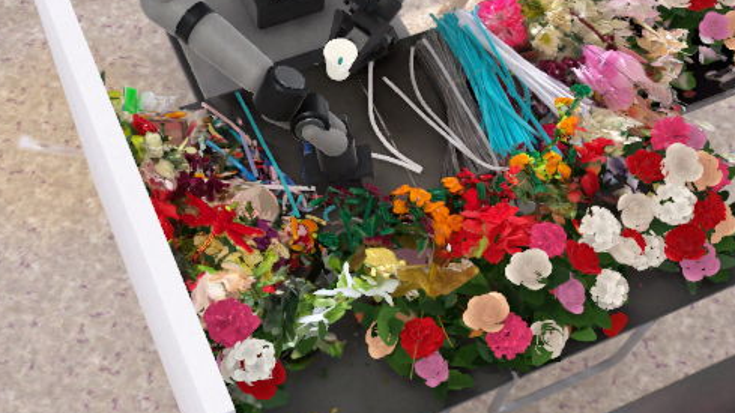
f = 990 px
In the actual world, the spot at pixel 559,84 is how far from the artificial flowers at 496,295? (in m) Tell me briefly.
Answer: Roughly 0.41 m in a straight line.
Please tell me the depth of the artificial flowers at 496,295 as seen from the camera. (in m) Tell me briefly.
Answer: 1.35 m, roughly.
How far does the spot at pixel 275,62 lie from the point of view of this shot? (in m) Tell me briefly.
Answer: Estimated at 2.09 m.
